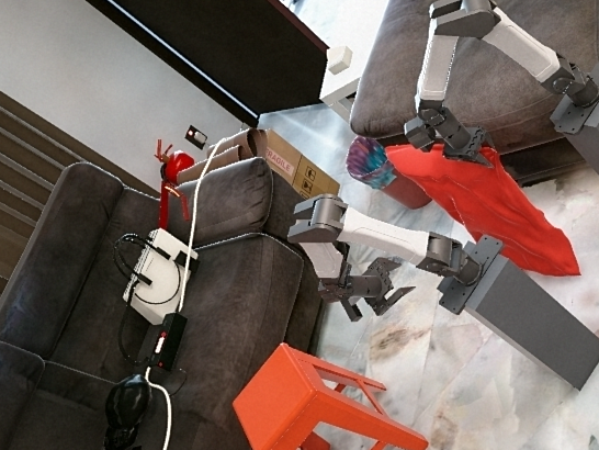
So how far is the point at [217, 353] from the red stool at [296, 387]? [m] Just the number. 0.47
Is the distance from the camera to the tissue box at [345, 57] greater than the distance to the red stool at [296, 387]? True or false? True.
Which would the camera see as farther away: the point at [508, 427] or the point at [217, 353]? point at [217, 353]
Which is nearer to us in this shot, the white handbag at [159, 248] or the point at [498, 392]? point at [498, 392]
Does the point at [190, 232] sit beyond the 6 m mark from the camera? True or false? False.
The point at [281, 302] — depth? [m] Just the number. 2.45
